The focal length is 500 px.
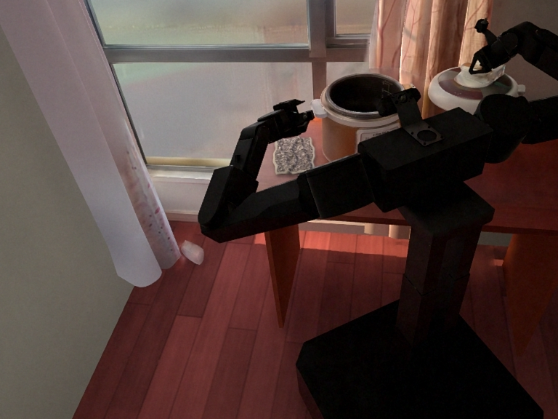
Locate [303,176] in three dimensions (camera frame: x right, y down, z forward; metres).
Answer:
(0.051, -0.069, 1.033)

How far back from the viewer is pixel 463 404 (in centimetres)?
154.1

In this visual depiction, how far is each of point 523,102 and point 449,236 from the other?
1.164ft

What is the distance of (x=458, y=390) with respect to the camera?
5.157 feet

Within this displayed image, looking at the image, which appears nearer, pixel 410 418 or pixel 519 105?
pixel 519 105

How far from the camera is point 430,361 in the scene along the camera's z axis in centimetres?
145.9

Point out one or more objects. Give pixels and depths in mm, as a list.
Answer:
- pot (358, 95): 1675 mm

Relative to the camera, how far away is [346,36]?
1847 mm

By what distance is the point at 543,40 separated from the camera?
1.263m

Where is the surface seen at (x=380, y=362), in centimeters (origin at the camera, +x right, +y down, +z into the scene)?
(34.0, 51.3, 166.4)

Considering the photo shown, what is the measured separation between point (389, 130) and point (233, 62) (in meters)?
0.799

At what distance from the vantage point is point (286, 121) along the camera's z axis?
140.6cm

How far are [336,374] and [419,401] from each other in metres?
0.273

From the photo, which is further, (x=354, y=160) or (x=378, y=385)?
(x=378, y=385)

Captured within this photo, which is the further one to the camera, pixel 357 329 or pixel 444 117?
pixel 357 329

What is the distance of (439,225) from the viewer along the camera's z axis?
1.010 m

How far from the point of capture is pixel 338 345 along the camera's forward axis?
5.655 ft

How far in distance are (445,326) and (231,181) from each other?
2.239 ft
